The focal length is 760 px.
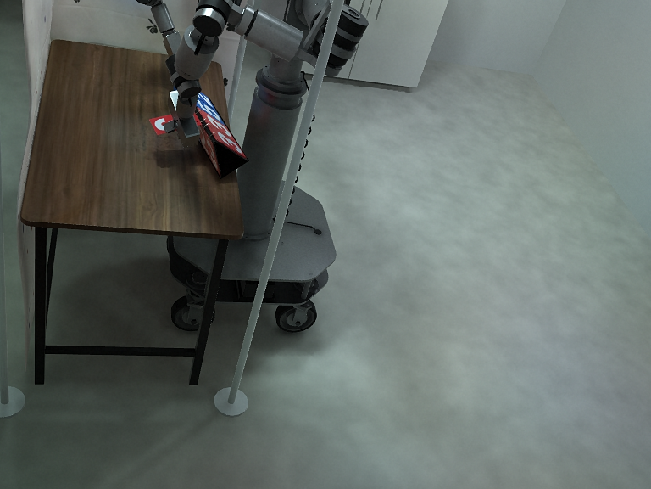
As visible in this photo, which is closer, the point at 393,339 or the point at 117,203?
the point at 117,203

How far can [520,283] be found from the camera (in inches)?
140.79

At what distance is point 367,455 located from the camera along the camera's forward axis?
2.649m

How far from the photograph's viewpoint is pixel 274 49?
1.900m

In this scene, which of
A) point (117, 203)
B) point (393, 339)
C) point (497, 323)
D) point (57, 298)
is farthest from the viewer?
point (497, 323)

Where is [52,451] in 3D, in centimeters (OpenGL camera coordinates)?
(-84.1, -63.5, -238.8)

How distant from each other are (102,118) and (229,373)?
98.7 centimetres

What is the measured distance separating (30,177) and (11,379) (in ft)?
2.472

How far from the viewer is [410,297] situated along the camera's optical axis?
3312 millimetres

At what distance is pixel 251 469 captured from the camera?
250.3cm

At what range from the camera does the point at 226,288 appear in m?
2.733

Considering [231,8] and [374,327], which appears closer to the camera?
[231,8]

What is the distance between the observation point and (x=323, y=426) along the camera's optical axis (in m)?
2.696

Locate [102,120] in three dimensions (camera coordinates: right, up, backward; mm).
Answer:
(-707, 392, -2461)

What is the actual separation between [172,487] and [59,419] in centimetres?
42.9

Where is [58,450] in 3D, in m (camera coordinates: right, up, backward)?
(-0.822, -0.635, -2.395)

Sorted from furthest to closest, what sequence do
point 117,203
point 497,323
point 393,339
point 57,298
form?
1. point 497,323
2. point 393,339
3. point 57,298
4. point 117,203

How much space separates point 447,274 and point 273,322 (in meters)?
0.916

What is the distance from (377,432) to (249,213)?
0.904m

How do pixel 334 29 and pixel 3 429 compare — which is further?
pixel 3 429

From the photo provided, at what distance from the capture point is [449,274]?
3.494m

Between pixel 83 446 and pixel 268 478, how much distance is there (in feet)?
1.932

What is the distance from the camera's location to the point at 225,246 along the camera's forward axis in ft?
7.466
